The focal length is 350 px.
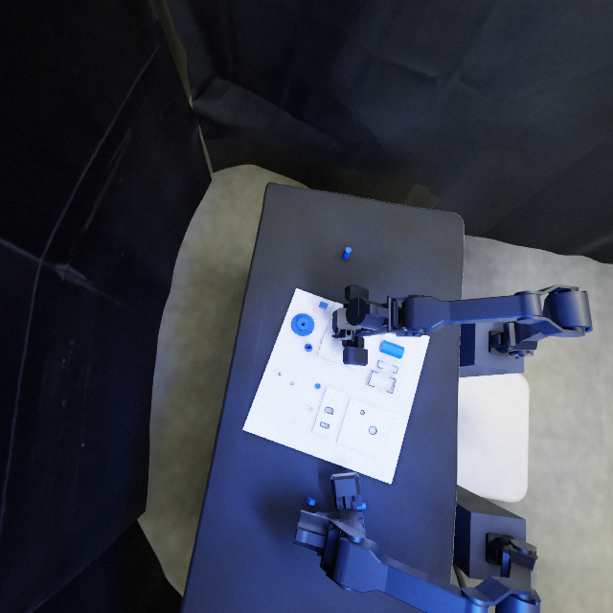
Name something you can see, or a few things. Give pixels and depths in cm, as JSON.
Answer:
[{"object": "large blue gear", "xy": [300, 321], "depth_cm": 89.6}]

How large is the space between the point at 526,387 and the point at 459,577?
782mm

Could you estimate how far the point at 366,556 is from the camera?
54.8cm

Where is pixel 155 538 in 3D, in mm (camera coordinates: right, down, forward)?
(-617, 951, 1419)

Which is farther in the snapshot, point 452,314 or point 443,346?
point 443,346

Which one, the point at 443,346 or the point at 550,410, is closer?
the point at 443,346

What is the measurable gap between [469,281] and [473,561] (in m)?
1.314

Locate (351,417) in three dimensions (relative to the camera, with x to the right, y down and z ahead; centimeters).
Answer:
(11.1, 27.5, 86.0)

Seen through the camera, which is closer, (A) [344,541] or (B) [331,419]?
(A) [344,541]

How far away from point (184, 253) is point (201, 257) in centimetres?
8.7

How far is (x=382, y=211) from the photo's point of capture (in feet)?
3.351

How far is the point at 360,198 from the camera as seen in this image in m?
1.025

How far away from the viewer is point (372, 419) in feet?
2.832

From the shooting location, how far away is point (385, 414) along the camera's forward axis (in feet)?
2.850

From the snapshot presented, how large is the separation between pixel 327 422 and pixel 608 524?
1663 mm

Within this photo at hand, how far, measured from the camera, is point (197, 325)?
5.380 ft

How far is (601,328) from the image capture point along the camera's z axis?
1.805 m

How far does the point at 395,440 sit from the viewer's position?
86.4cm
